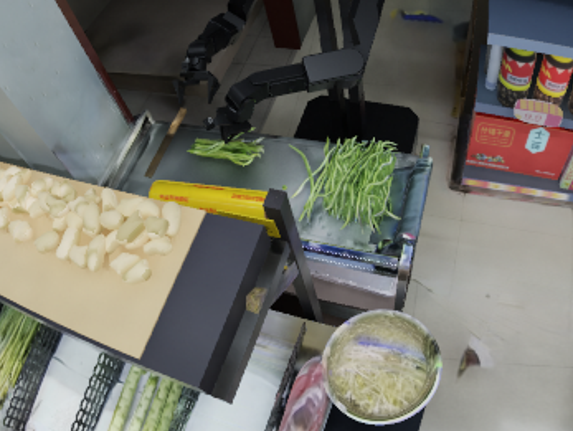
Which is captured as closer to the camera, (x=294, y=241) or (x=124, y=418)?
(x=294, y=241)

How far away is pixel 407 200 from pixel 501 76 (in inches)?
37.61

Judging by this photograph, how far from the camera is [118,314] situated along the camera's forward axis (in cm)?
101.2

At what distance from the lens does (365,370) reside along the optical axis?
1331 millimetres

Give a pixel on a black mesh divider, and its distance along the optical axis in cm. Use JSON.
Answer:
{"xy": [101, 367], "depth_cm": 140.9}

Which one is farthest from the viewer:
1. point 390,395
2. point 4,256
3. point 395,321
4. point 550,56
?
point 550,56

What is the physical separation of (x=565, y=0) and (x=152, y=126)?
172.7 centimetres

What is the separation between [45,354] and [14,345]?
16.3 cm

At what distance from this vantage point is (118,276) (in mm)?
1061

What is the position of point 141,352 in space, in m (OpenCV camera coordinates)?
(-0.297, 0.289, 0.961)

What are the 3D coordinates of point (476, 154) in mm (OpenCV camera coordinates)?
(934, -285, 2264)

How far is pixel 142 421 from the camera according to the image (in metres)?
1.40

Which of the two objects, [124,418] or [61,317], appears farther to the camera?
[124,418]

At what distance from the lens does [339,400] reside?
4.158 ft

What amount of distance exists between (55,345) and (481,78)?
2.08 metres

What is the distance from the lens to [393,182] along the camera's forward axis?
140.4 cm

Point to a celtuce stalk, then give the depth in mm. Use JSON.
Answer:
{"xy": [119, 413], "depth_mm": 1399}

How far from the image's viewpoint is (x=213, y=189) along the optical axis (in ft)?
4.54

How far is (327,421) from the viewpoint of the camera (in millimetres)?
1392
